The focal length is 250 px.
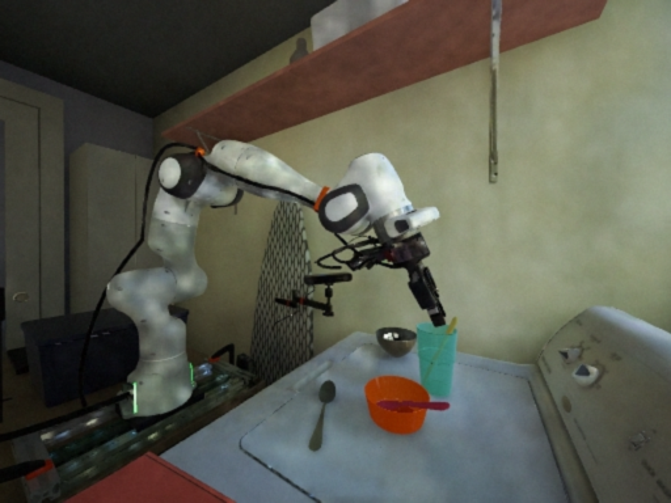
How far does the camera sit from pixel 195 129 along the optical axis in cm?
121.1

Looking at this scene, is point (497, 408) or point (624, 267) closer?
point (497, 408)

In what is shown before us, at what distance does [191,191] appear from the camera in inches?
22.75

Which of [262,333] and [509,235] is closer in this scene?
[509,235]

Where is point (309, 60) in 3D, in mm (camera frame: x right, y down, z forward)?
(-80, -600, 778)

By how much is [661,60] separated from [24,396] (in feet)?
6.647

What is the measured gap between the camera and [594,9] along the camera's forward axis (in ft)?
2.018

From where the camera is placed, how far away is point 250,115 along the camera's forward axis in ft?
3.590

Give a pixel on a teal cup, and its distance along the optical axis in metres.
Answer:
(443, 346), 0.520 metres

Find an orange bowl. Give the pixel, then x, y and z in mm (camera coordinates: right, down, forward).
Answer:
(405, 417), at (116, 274, 409)

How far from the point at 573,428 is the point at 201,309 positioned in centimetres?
175.7

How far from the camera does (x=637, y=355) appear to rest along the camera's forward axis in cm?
37.5

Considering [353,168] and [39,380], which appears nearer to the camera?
[353,168]

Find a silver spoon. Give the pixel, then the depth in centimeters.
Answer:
(329,385), 54.4 centimeters

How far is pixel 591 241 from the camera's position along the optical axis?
0.648 m

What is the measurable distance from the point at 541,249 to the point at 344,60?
820 mm

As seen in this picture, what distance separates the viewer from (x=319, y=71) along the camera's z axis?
823 mm

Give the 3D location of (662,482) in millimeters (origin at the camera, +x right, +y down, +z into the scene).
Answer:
(316, 224, 239)

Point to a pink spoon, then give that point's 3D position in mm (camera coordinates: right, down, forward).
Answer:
[438, 406], at (164, 247, 394)

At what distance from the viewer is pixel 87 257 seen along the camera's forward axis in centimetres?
140.6

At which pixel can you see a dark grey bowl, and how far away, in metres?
(400, 350), 0.688 metres

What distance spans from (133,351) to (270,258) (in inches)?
24.31
